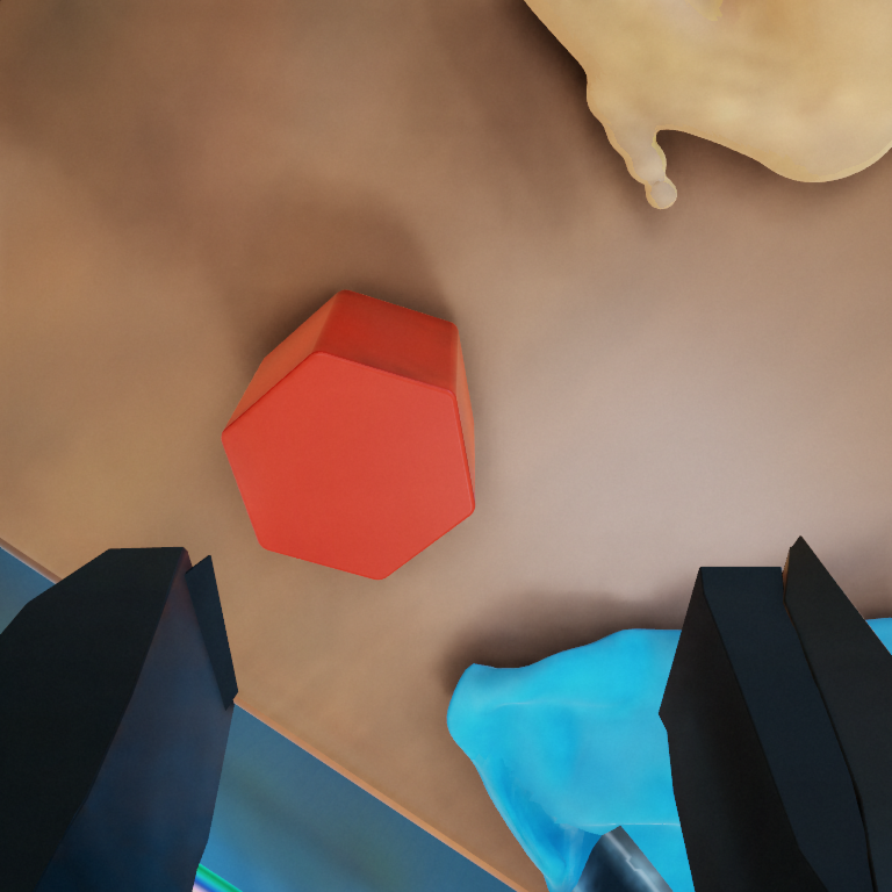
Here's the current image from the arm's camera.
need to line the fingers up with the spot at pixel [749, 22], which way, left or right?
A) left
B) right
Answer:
B)
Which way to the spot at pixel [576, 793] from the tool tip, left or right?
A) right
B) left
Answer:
A)
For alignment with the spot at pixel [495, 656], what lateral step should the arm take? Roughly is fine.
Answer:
right by 0.01m
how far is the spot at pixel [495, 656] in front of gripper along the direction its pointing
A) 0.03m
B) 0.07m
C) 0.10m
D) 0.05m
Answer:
D)
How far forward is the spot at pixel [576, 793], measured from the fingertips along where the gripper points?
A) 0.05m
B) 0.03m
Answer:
B)
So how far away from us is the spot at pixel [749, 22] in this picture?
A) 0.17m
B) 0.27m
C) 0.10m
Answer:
C)
